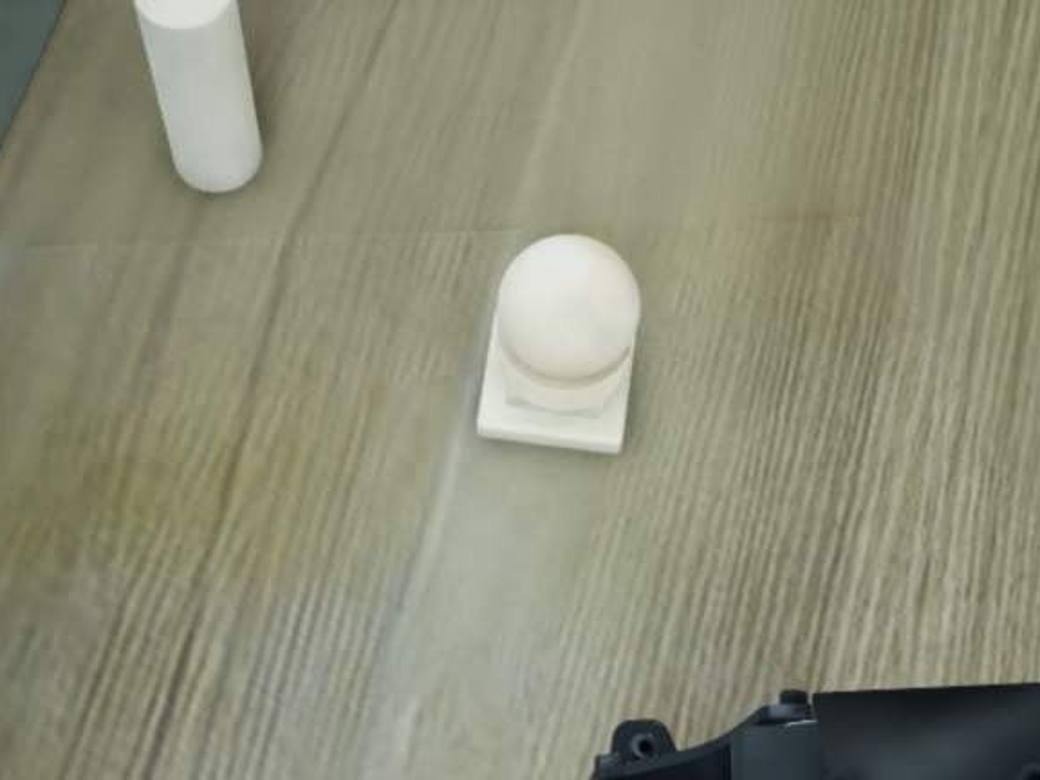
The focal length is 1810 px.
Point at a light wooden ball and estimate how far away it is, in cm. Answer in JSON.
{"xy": [571, 309], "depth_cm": 49.9}
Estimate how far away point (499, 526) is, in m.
0.549
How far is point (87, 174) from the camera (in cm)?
59.3
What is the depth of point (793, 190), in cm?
60.3
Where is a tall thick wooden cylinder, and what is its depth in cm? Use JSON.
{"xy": [212, 73], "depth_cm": 53.4}
